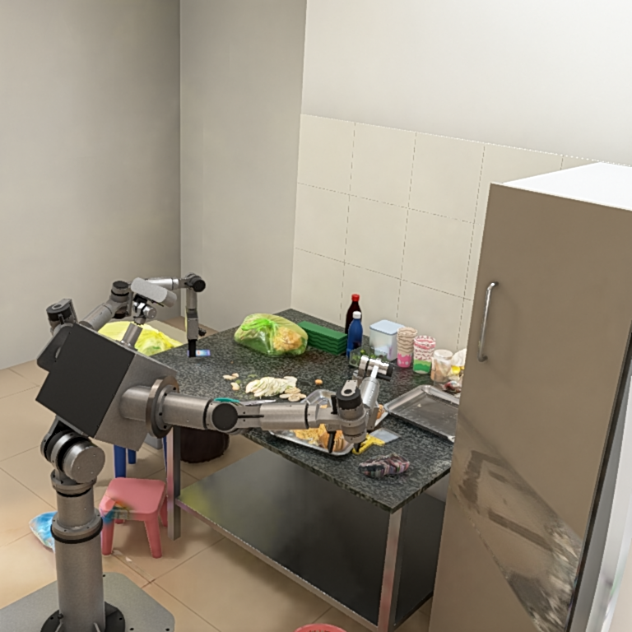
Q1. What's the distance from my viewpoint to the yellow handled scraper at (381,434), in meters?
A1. 2.55 m from the camera.

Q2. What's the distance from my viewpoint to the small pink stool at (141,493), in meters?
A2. 3.19 m from the camera.

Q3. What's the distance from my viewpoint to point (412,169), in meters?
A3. 3.02 m from the camera.

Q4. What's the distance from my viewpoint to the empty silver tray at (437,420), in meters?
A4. 2.67 m from the camera.

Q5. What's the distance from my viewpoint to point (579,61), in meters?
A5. 2.51 m from the camera.

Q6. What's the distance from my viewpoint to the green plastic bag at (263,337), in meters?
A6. 3.11 m from the camera.

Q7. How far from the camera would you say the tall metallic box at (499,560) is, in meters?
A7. I'd estimate 2.29 m.

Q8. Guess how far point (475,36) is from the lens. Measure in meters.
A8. Point (475,36) sits about 2.72 m away.

